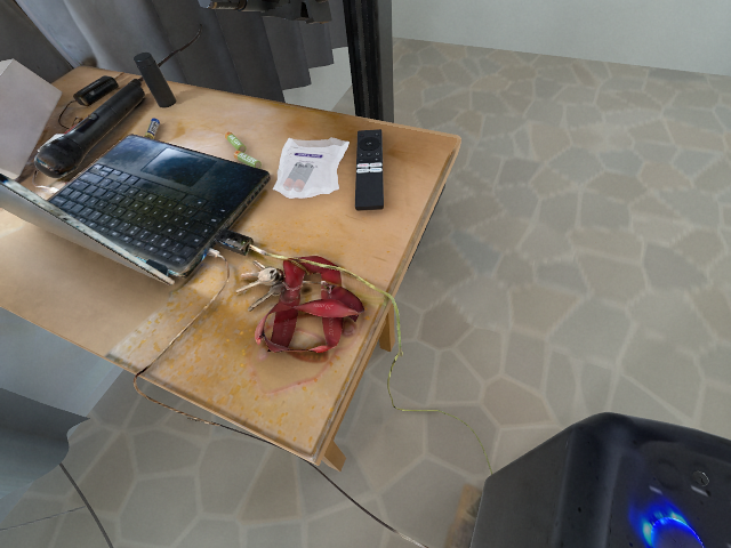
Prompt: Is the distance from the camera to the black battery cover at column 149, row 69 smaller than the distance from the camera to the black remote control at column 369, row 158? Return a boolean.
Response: False

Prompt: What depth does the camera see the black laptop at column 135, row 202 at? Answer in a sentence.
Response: From the viewpoint of this photo, the black laptop at column 135, row 202 is 547 millimetres away.

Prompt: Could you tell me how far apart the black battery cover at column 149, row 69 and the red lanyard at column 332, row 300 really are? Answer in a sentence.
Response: The distance of the black battery cover at column 149, row 69 from the red lanyard at column 332, row 300 is about 573 millimetres.

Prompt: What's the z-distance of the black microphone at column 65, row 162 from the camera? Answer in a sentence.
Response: The distance between the lens and the black microphone at column 65, row 162 is 594 millimetres.

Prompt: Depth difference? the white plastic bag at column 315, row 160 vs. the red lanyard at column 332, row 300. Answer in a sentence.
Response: The extra depth of the white plastic bag at column 315, row 160 over the red lanyard at column 332, row 300 is 139 millimetres.

